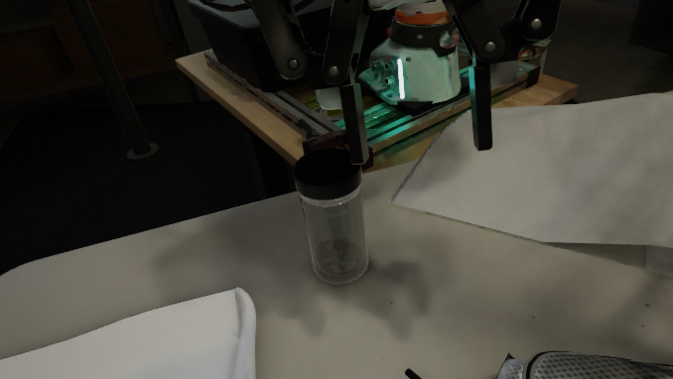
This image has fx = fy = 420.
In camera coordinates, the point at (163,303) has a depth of 35.4 cm.
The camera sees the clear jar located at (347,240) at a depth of 32.1 cm.
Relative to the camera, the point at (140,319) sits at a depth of 32.5 cm.
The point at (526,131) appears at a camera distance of 50.4 cm.
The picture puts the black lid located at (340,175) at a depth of 29.4 cm.
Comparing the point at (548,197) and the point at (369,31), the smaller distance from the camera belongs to the point at (548,197).
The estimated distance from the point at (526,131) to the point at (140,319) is 45.2 cm.
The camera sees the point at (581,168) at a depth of 42.5 cm.
